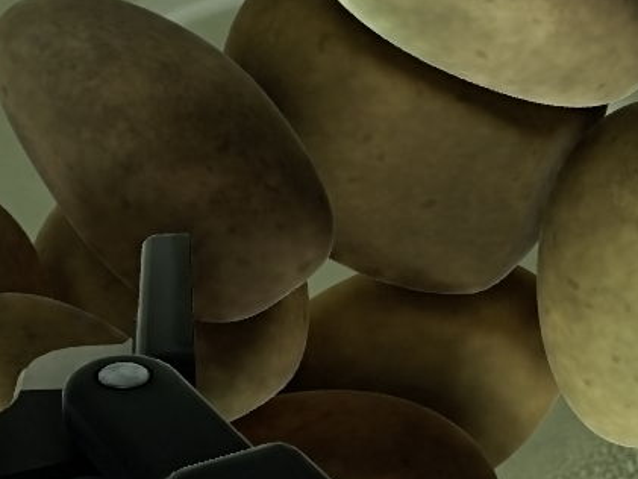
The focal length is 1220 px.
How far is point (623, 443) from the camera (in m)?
0.29
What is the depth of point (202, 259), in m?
0.23
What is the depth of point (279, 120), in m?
0.24
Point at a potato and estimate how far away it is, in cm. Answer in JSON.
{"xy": [153, 99], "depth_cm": 23.2}
